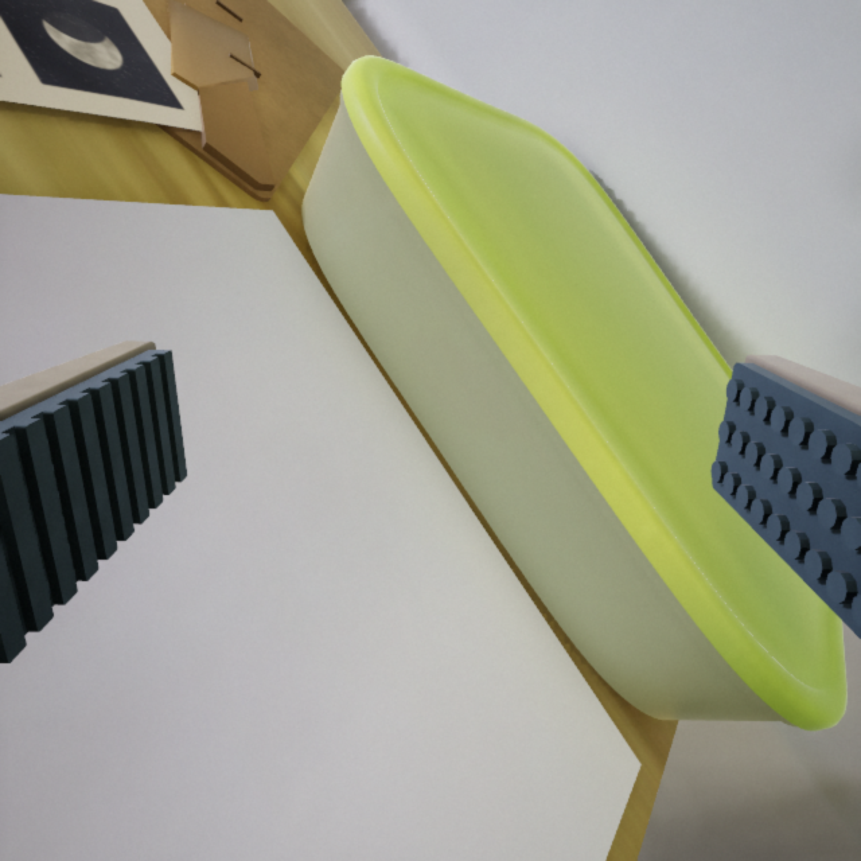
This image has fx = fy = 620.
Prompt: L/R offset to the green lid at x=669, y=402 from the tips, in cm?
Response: Right: 11.4 cm.

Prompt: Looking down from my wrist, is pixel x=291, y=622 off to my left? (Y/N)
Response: Y.

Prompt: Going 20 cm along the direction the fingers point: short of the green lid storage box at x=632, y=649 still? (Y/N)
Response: N.

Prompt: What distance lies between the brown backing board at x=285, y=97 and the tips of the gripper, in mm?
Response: Approximately 335 mm.

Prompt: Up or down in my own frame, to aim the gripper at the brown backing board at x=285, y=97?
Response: Up.

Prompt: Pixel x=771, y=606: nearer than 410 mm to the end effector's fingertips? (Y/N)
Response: Y.

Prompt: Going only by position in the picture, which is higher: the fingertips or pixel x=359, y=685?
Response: The fingertips.

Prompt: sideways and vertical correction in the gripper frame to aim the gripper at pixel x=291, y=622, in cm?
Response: Left: 4.6 cm and down: 9.0 cm.

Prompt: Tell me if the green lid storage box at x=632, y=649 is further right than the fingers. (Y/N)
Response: Y.

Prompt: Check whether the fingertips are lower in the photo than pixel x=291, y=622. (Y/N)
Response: N.

